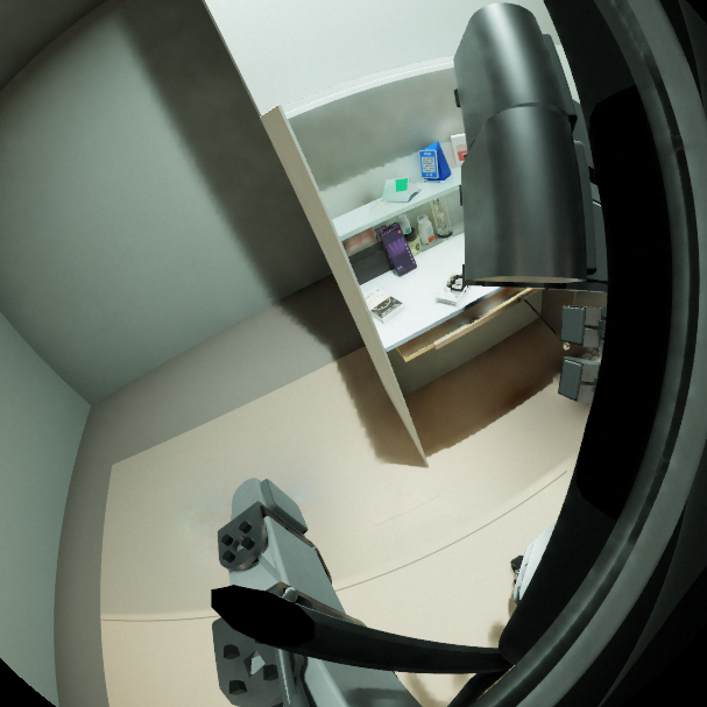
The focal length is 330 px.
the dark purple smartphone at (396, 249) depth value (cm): 96.4
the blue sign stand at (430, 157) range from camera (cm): 89.1
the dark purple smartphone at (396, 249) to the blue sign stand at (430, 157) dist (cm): 33.0
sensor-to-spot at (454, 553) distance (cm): 109.3
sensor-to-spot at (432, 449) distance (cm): 144.3
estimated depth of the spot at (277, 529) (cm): 9.6
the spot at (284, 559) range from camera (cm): 8.1
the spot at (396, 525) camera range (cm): 125.5
